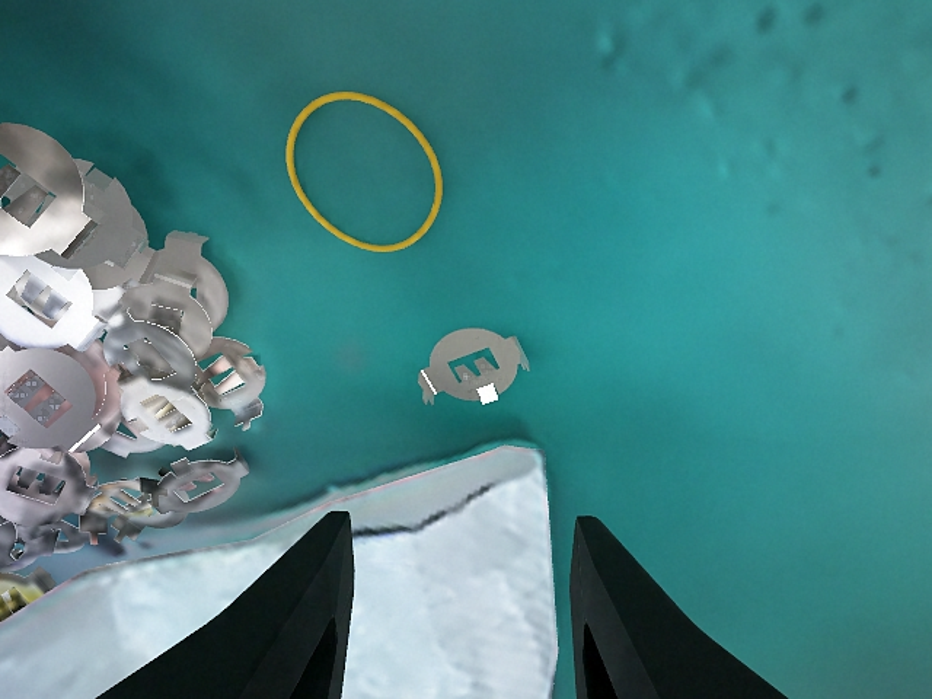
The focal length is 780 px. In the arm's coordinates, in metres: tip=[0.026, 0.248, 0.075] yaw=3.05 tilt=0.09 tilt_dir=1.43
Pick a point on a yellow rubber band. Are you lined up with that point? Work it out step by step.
Yellow rubber band: at (439, 179)
Going straight down, the gripper lands at: (470, 354)
Offset right in the image ≈ -0.005 m
Offset up in the image ≈ 0.038 m
Image right, in the arm's axes = (cos(yaw), sin(yaw)) = (cos(3.05), sin(3.05)) = (-0.996, 0.091)
Image up, in the arm's axes = (-sin(yaw), cos(yaw)) = (-0.091, -0.996)
Move = offset right × image right + offset up × image up = -0.005 × (-0.996, 0.091) + 0.038 × (-0.091, -0.996) = (0.002, -0.038) m
New position = tip + move = (0.026, 0.248) + (0.002, -0.038) = (0.028, 0.210) m
Length of the move = √(0.002² + (-0.038)²) = 0.038 m
Lined up (within 0.02 m)? 0.038 ≥ 0.02, so no
